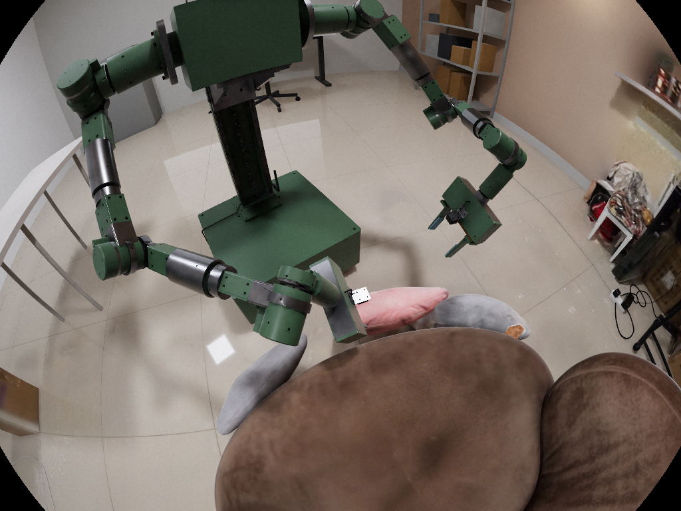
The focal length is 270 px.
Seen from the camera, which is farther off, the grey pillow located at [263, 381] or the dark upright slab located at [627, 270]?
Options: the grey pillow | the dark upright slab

the dark upright slab

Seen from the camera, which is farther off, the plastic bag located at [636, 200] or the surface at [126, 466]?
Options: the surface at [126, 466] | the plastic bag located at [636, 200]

the plastic bag located at [636, 200]

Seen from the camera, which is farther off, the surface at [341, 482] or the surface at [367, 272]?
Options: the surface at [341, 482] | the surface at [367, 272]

the surface at [367, 272]

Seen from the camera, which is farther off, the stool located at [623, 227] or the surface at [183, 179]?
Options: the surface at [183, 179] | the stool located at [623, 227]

the surface at [183, 179]

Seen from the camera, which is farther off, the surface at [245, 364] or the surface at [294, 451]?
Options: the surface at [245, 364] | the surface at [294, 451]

the surface at [245, 364]

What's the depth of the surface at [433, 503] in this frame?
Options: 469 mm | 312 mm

312 mm

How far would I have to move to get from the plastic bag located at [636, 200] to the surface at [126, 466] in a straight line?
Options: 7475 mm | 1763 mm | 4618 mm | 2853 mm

2853 mm

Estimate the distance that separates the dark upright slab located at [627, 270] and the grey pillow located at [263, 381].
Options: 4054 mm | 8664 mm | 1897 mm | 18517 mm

1897 mm

